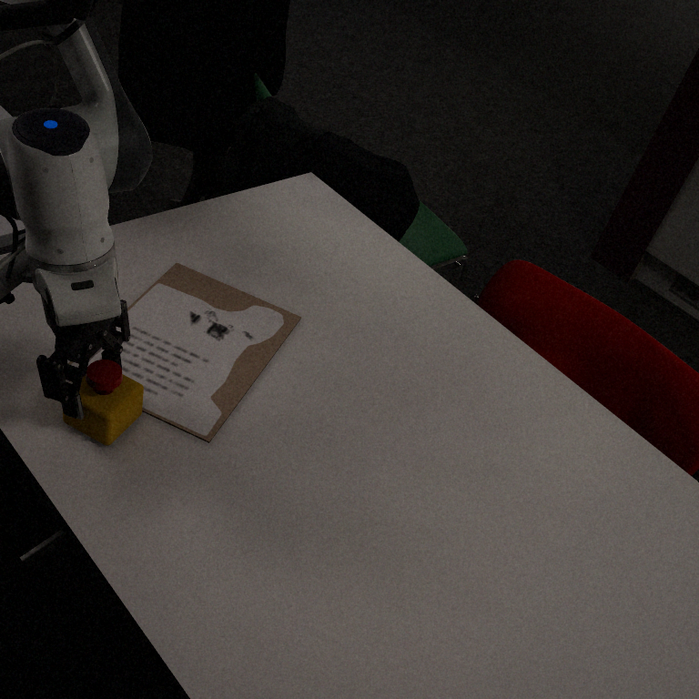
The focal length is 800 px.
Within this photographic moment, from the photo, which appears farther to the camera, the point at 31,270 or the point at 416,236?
the point at 416,236

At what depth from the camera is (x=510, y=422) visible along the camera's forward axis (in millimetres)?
1146

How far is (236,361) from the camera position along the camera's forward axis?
3.636ft

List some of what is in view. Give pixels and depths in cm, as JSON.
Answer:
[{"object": "stop button box", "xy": [105, 412], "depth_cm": 92.5}, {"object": "cardboard sheet", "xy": [222, 343], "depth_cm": 112.9}, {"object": "dark grey garment", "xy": [248, 167], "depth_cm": 169.2}]

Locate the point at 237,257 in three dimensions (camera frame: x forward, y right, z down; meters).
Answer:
(1.289, -0.182, -0.149)

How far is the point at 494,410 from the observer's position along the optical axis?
115.9 cm

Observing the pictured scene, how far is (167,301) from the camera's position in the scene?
116.8 cm

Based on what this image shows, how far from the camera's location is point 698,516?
3.584ft

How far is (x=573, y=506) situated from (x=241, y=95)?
116.6cm

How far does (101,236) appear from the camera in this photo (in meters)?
0.811

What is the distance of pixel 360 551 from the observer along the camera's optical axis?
3.052ft

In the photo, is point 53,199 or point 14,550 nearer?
point 53,199

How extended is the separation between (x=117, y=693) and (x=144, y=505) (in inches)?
29.13

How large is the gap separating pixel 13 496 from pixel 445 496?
3.609 ft

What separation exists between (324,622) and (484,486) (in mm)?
302

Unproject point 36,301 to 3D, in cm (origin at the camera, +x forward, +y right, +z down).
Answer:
(111.3, -43.6, -6.7)

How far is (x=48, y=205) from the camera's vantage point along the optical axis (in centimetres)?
75.6

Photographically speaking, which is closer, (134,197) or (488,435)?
(488,435)
